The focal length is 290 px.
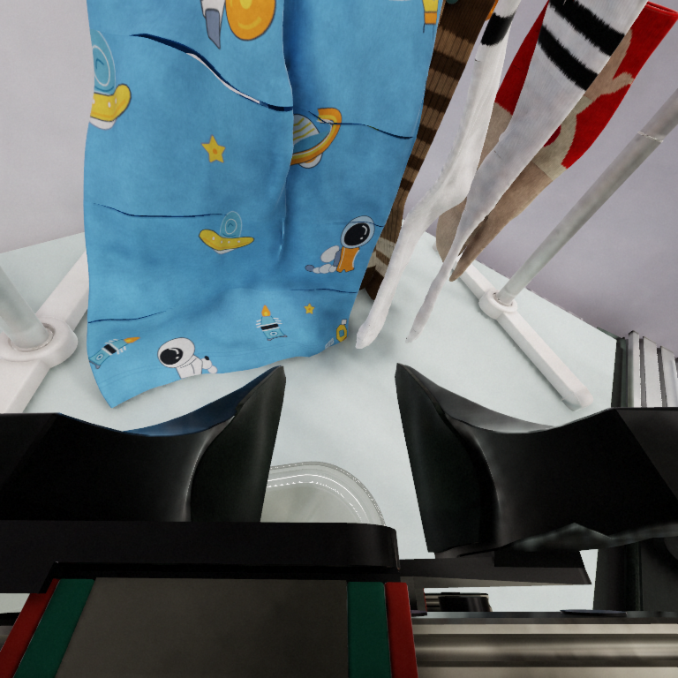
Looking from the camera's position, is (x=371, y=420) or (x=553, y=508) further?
(x=371, y=420)

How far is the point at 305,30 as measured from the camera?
0.17 meters

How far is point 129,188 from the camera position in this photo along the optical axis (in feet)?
0.56

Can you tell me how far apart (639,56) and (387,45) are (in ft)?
0.50

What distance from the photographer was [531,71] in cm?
19.7

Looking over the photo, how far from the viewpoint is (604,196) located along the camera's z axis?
0.33 metres

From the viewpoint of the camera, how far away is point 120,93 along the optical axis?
0.15 metres

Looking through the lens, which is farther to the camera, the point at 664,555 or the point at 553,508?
the point at 664,555

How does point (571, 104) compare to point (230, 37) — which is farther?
point (571, 104)

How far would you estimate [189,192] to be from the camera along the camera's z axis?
0.602 feet

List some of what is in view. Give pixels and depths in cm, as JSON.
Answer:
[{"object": "white sock", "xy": [574, 25], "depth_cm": 16.2}, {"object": "blue printed cloth", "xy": [280, 264], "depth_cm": 29.5}]

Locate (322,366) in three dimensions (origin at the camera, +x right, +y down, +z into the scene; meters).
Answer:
(-0.019, 0.033, 0.344)

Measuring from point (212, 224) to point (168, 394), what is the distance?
17.3 centimetres

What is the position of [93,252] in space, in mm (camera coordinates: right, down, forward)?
(-163, -57, 192)

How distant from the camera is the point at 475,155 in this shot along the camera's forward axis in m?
0.19

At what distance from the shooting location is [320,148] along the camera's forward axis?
20.7 centimetres

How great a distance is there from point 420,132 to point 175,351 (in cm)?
33.1

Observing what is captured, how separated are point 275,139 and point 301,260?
0.11 m
